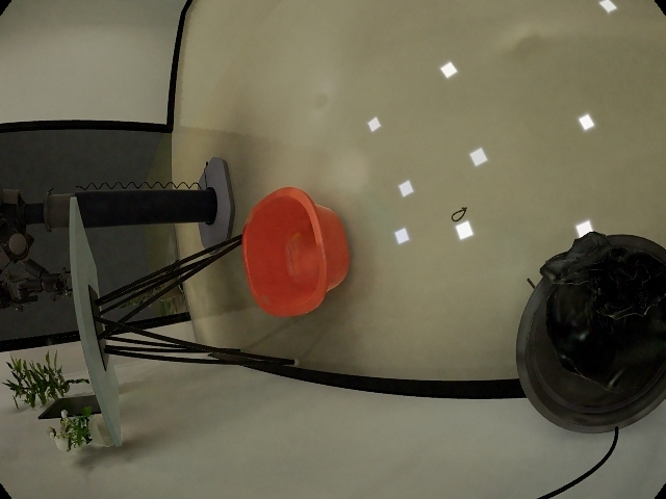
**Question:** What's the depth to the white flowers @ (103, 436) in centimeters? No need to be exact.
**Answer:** 39 centimeters

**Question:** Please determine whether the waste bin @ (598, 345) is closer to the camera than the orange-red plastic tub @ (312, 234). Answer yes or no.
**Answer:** yes

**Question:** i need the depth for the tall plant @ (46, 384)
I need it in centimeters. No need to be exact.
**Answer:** 63 centimeters

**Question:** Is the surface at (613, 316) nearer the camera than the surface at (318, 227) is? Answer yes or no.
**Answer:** yes

